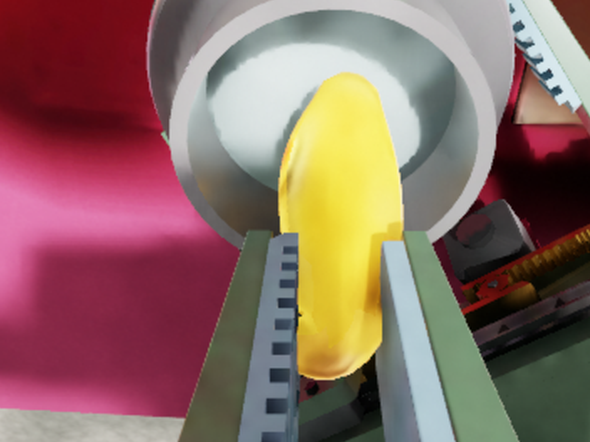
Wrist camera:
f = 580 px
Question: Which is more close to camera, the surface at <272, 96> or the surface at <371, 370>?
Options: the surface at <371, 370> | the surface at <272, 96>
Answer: the surface at <272, 96>

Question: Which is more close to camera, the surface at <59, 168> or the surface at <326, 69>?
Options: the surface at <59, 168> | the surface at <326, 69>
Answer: the surface at <326, 69>

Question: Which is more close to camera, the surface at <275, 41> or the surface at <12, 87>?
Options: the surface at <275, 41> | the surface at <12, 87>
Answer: the surface at <275, 41>

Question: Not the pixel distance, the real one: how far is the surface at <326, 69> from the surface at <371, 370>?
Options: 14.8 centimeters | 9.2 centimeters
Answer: 9.2 centimeters

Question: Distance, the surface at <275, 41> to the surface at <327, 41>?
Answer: 1.1 centimeters.

